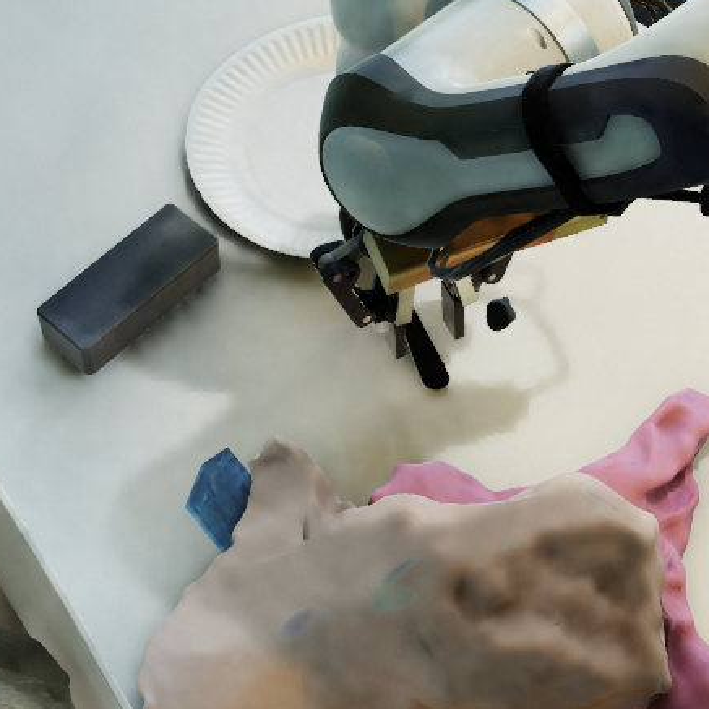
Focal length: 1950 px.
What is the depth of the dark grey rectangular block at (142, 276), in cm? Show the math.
Actual span ≈ 13.1 cm
Opposite edges: (56, 348), (203, 227)
Span in the image = √((203 − 56)² + (348 − 227)²) = 190 px
Distance from the camera = focal length × actual span ÷ span in the image = 1950 × 13.1 ÷ 190 = 134.4 cm
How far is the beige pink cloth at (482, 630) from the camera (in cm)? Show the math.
Actual span ≈ 28.4 cm
Opposite edges: (206, 571), (669, 671)
Span in the image = √((669 − 206)² + (671 − 571)²) = 474 px
Distance from the camera = focal length × actual span ÷ span in the image = 1950 × 28.4 ÷ 474 = 116.8 cm
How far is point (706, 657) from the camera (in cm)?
116.1
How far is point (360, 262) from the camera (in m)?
1.345
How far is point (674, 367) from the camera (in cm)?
128.7
